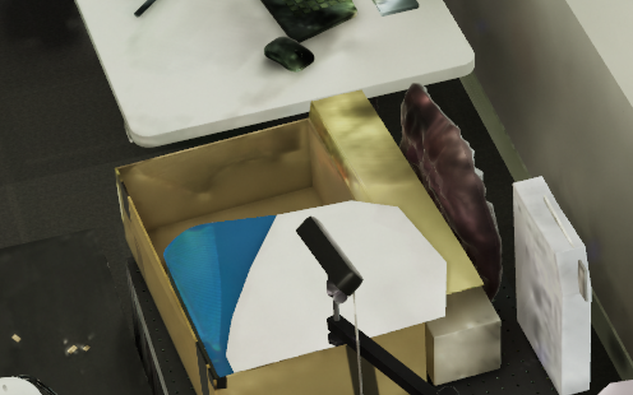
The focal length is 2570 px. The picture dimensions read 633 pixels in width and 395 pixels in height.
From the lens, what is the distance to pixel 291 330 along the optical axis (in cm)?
396.5

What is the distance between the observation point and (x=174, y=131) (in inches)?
188.28

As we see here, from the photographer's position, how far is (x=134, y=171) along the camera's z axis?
4.33 meters

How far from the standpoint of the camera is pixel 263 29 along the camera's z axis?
5.00m

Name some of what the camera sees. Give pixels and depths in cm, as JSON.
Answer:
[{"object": "mouse", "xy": [280, 50], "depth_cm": 490.3}]

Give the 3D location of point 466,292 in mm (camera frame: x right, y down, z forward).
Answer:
(240, 152, 4122)

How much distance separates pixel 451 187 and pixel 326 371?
361 mm

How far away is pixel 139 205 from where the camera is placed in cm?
437.8

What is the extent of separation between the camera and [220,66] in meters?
4.92

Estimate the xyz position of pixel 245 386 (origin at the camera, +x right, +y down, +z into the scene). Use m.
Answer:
(-0.109, 0.291, 3.958)

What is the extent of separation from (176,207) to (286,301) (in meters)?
0.47

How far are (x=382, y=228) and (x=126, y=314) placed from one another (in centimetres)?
149.2

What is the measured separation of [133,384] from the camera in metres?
4.27

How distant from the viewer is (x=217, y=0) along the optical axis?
16.659ft
